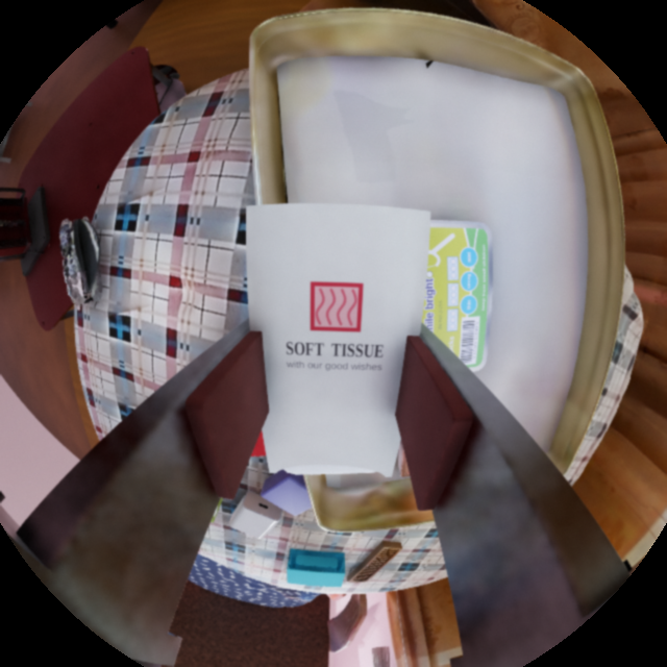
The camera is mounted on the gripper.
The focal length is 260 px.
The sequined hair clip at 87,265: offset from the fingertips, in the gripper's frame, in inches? Go 7.3 in to the left, 1.4 in up and 2.6 in forward.
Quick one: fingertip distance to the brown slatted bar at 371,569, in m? It's 0.327 m.
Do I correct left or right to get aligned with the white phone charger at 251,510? That's left.
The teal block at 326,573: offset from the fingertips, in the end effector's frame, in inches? The TCP reaches the teal block at 326,573 after a tool-frame translation of 0.4 in to the left, 11.1 in down and 1.4 in forward.
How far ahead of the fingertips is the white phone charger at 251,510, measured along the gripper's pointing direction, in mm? The white phone charger at 251,510 is 53 mm ahead.
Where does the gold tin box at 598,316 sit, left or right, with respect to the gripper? Right, as far as I can tell.
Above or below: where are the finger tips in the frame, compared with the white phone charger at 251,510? The finger tips appear above the white phone charger at 251,510 in the frame.
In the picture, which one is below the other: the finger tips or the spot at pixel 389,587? The spot at pixel 389,587 appears below the finger tips in the picture.
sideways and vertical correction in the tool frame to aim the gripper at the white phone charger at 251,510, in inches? Aligning the claw with the white phone charger at 251,510 in the gripper's own frame takes 2.9 in to the left and 6.9 in down.
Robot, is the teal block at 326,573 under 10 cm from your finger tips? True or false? False
